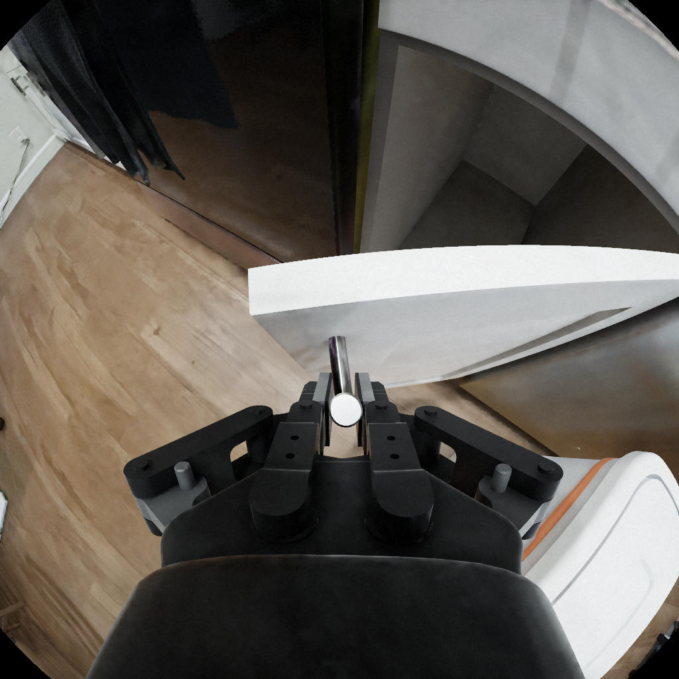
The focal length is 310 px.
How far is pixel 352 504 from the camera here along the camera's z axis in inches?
2.56

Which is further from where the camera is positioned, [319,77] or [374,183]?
[374,183]

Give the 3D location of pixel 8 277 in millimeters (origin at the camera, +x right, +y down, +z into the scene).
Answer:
(-1714, -321, 898)

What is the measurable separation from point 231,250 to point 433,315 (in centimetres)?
73.5

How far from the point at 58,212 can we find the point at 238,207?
1357mm

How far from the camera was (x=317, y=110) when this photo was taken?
194mm

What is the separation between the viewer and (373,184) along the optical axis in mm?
320

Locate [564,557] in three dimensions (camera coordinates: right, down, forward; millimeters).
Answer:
(207, 200, 177)

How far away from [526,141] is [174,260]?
110.4 cm

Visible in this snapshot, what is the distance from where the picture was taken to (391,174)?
1.079 ft

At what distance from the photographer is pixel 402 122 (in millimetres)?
251

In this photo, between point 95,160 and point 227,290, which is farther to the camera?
point 95,160

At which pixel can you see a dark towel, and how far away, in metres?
(107, 136), 0.259 metres

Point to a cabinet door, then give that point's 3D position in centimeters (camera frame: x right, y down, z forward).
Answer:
(467, 298), at (4.3, -1.4, 9.6)

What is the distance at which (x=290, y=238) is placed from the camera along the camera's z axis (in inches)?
18.91

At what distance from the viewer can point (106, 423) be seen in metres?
0.756

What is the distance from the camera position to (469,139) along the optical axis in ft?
2.273

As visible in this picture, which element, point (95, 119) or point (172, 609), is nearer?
point (172, 609)

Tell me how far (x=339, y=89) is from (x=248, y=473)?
0.247 m
